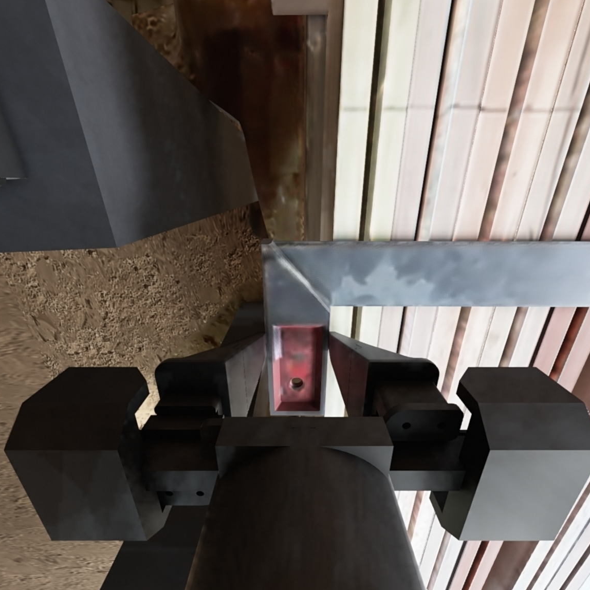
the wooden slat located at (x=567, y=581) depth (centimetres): 30
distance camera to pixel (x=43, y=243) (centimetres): 16
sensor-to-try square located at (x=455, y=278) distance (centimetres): 16
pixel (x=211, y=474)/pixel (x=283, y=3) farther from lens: pixel (x=283, y=3)
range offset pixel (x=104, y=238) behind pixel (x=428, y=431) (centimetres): 7
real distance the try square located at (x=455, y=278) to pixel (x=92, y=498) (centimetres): 20
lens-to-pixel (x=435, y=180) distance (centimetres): 15
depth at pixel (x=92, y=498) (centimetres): 9
